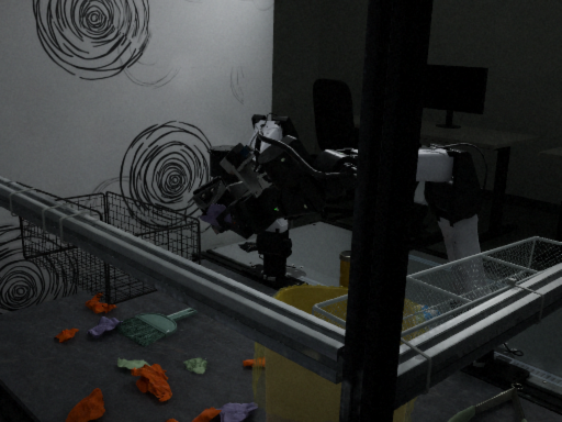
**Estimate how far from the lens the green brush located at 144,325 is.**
142.5 cm

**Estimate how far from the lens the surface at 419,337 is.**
54.3 cm

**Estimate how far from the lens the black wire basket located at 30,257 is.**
97.0 cm

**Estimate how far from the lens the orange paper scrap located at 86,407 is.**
109.4 cm

